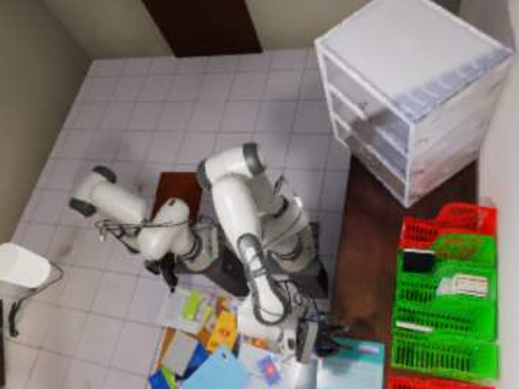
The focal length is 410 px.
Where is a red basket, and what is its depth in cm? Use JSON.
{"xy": [489, 227], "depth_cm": 120.8}
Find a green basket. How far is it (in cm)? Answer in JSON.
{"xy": [482, 330], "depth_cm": 115.6}
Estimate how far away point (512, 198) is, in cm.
100.9
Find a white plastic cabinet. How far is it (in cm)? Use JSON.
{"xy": [419, 65], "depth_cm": 114.0}
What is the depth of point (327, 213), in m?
2.581
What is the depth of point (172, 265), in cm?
190.2
